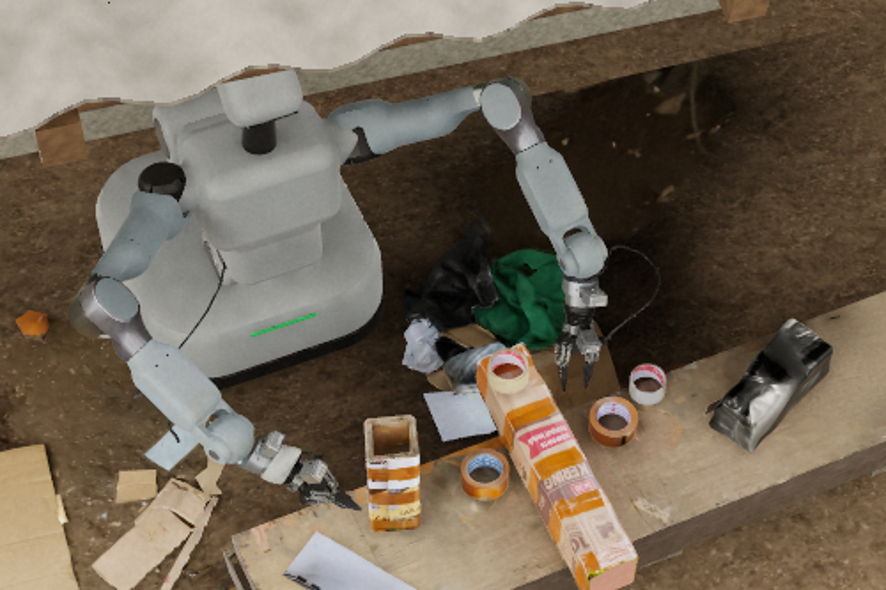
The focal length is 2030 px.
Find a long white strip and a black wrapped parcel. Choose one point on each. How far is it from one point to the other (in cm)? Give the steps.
Long white strip: pixel (325, 558), depth ~ 422.0 cm
Black wrapped parcel: pixel (746, 401), depth ~ 441.4 cm
Offset across the image ~ 94.6 cm
Depth offset = 441.4 - 422.0 = 19.4 cm
Total distance = sqrt(offset across the image**2 + depth offset**2) = sqrt(94.6**2 + 19.4**2) = 96.6 cm
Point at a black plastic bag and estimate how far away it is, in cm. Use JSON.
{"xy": [445, 300], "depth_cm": 494.2}
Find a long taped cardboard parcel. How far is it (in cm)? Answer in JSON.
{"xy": [576, 504], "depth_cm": 422.5}
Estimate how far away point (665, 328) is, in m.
4.981
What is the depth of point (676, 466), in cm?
443.0
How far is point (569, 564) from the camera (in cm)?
424.4
